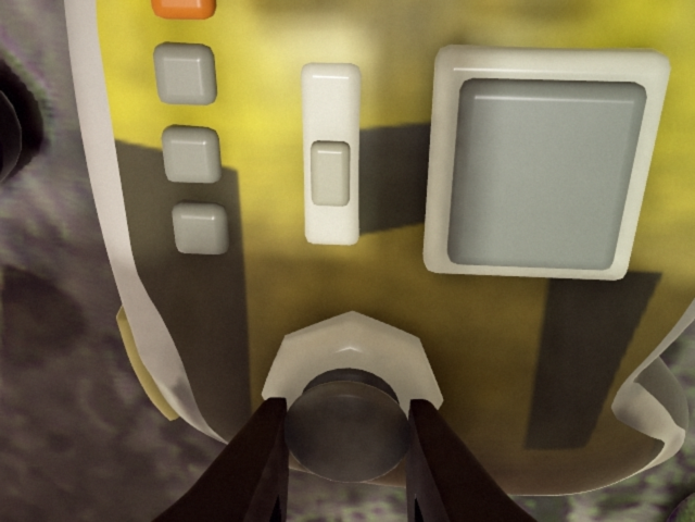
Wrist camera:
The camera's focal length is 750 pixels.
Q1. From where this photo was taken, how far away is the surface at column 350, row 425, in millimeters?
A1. 106 millimetres

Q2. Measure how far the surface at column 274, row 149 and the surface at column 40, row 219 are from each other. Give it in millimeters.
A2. 72 millimetres

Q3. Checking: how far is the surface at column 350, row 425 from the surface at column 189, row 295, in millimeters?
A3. 31 millimetres

